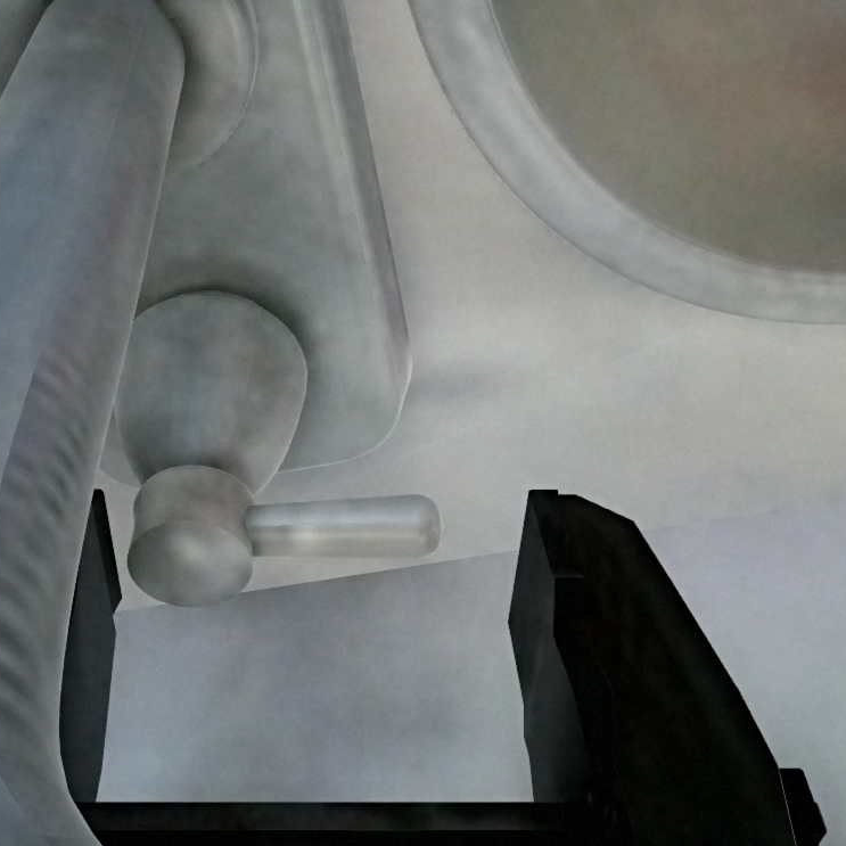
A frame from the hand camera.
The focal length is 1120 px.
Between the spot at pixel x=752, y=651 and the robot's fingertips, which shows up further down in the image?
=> The spot at pixel x=752, y=651
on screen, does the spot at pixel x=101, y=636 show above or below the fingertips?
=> Below
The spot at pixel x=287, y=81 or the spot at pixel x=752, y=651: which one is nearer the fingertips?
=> The spot at pixel x=287, y=81
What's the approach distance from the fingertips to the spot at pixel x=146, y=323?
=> 37 millimeters
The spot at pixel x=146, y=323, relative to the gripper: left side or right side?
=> Left
